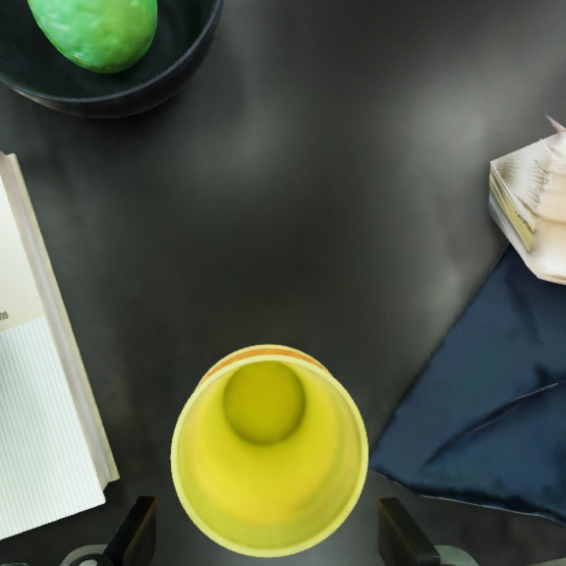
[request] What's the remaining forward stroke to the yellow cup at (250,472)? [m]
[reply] I'd say 0.037 metres.
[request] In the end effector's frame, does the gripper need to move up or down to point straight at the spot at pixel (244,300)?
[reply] In the gripper frame, pointing straight at the spot at pixel (244,300) requires the gripper to move up.
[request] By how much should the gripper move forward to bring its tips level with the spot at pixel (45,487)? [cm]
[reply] I'd say 6.7 centimetres.
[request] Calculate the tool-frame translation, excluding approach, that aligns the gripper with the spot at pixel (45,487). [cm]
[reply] The alignment correction needed for the spot at pixel (45,487) in gripper coordinates is 13.1 centimetres to the left and 2.3 centimetres down.
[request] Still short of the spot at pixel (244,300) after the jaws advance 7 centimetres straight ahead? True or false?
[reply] True.
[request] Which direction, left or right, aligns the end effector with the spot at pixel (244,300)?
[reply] Should be left.
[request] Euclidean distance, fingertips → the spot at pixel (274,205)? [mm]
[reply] 190 millimetres.
